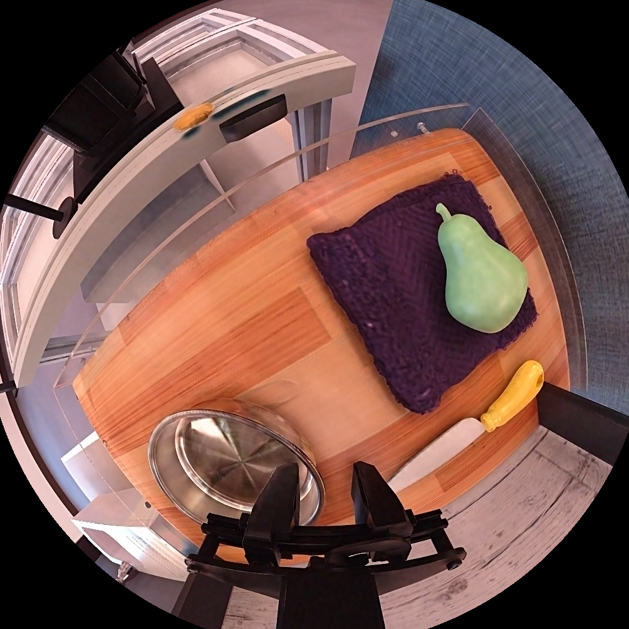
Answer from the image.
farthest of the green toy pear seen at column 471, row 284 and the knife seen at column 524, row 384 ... the knife
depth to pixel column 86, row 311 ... 24.9 in
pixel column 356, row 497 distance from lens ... 3.3 in
